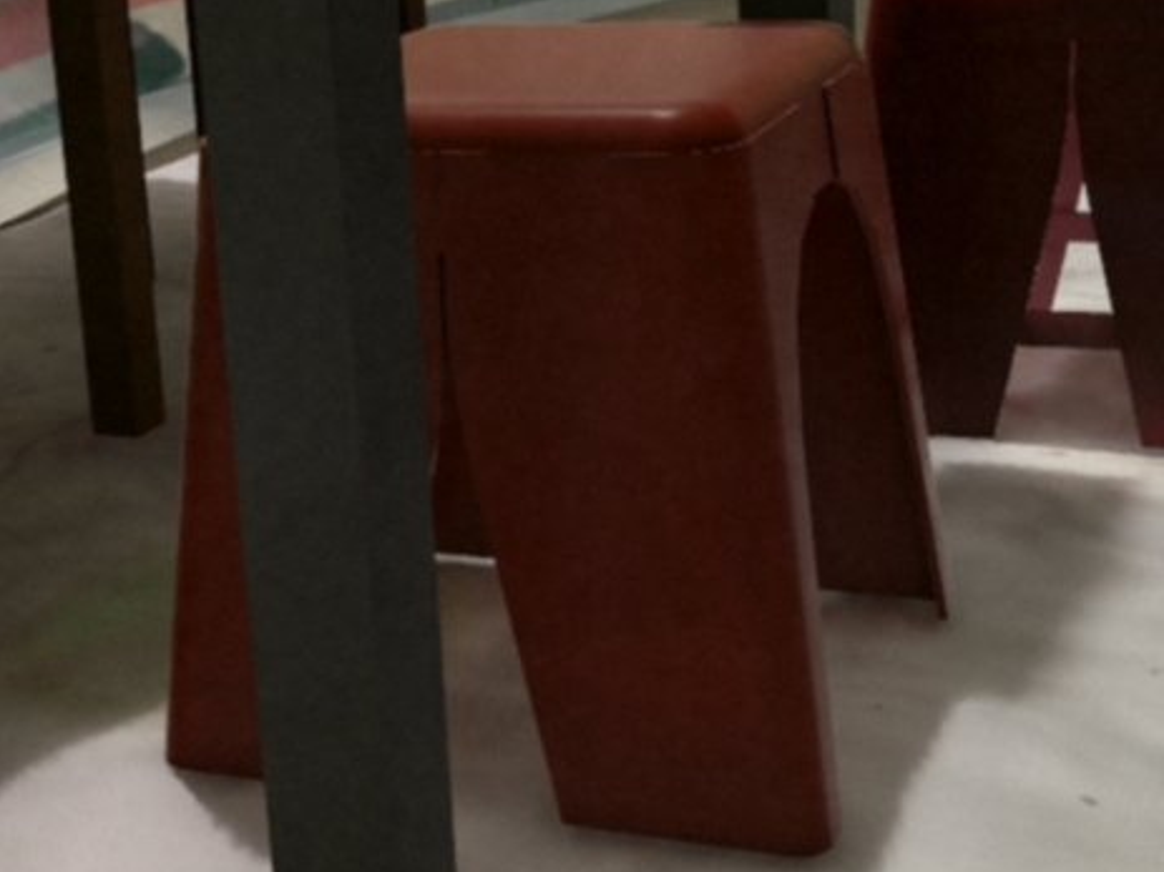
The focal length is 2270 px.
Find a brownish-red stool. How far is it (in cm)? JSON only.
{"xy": [634, 405], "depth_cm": 75.7}
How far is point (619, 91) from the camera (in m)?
0.77
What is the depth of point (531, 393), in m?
0.77
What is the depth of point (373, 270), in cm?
64.1
